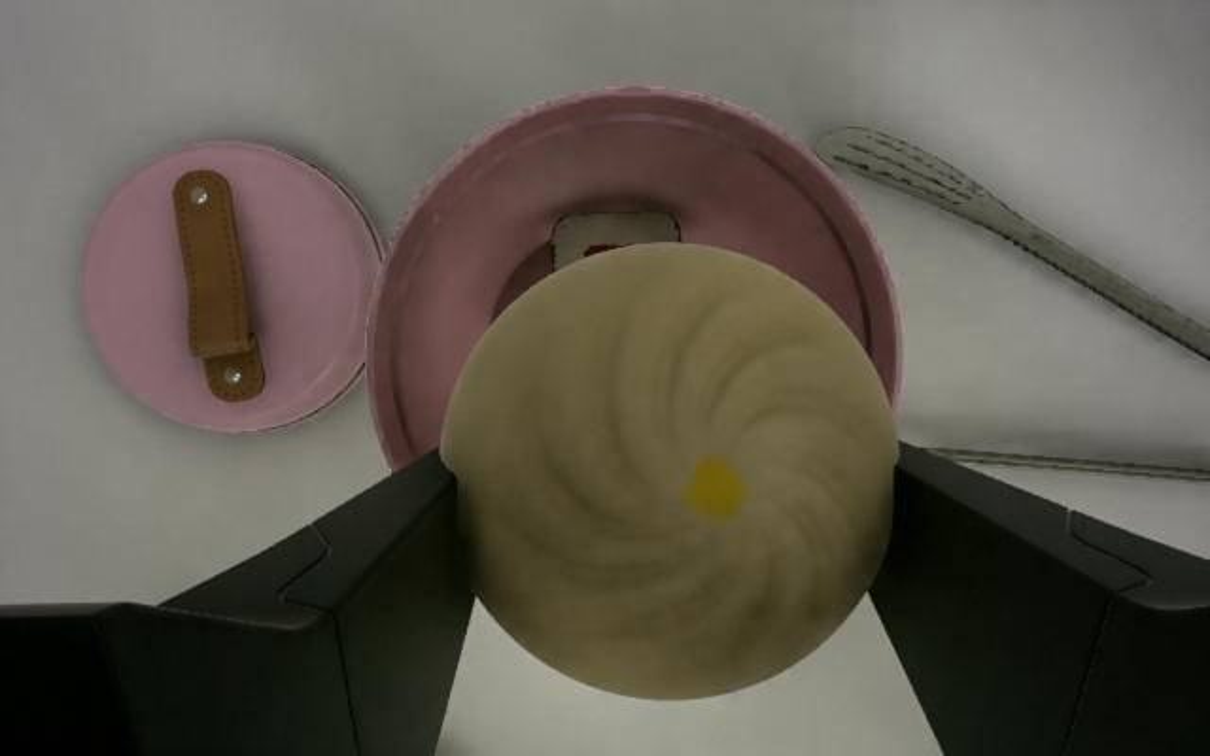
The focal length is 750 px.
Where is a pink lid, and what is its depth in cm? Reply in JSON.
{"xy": [280, 274], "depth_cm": 27.4}
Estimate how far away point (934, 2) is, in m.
0.29
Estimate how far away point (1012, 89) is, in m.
0.29
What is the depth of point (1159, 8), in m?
0.29
